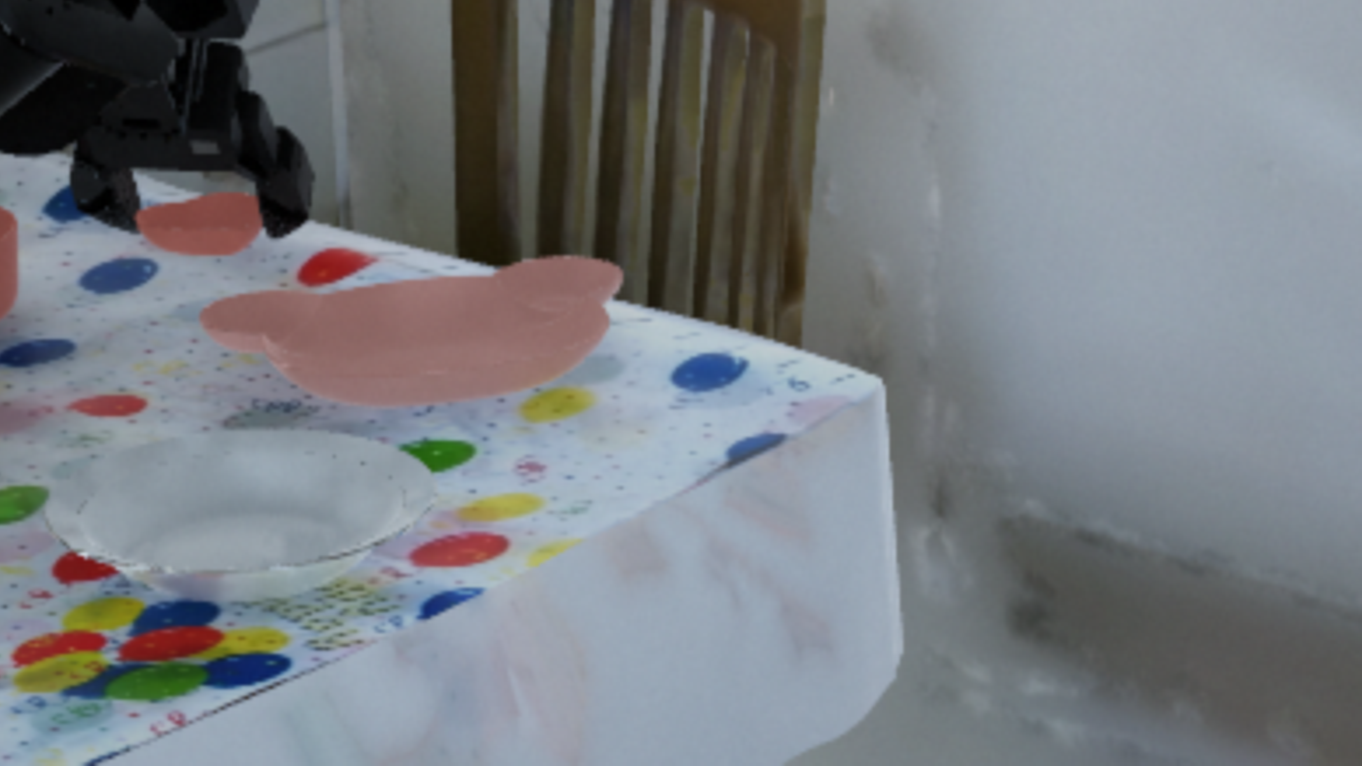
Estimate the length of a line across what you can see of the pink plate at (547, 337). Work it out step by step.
Real size: about 18.5 cm
Edges: (270, 357), (608, 317)
Size in the image = sqrt((608 - 270)^2 + (357 - 317)^2) = 340 px
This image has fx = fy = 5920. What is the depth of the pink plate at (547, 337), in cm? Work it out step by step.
Depth = focal length * real size / size in the image = 5920 * 18.5 / 340 = 322.1 cm
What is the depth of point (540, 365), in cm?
315.2
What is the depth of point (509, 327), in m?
3.264
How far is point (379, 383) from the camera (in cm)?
313.4
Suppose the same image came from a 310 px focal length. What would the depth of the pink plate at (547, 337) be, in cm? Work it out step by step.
Depth = focal length * real size / size in the image = 310 * 18.5 / 340 = 16.9 cm
